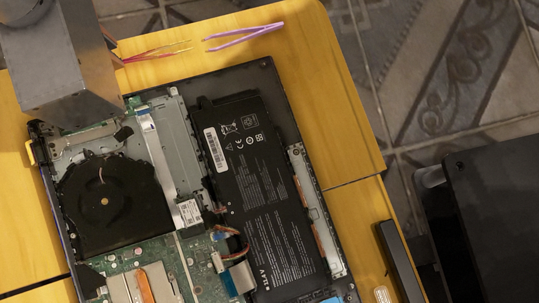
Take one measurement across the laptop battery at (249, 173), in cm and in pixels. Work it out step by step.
True span ≈ 17.7 cm
Opposite edges: (225, 103), (292, 298)
Span in pixels = √((292 − 225)² + (298 − 103)²) = 206 px
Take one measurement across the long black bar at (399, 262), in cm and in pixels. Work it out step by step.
True span ≈ 1.9 cm
Opposite edges: (389, 267), (409, 259)
Span in pixels = √((409 − 389)² + (267 − 259)²) = 22 px
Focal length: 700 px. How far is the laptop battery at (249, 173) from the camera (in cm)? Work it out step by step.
Distance = focal length × true span / span in pixels = 700 × 17.7 / 206 = 60.1 cm
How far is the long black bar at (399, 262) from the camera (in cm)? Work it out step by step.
Distance = focal length × true span / span in pixels = 700 × 1.9 / 22 = 60.5 cm
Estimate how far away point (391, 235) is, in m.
0.624
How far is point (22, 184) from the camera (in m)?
0.573
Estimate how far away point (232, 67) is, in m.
0.630
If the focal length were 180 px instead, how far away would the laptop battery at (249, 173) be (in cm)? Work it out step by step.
Distance = focal length × true span / span in pixels = 180 × 17.7 / 206 = 15.5 cm
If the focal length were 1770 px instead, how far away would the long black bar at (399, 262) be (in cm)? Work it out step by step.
Distance = focal length × true span / span in pixels = 1770 × 1.9 / 22 = 152.9 cm
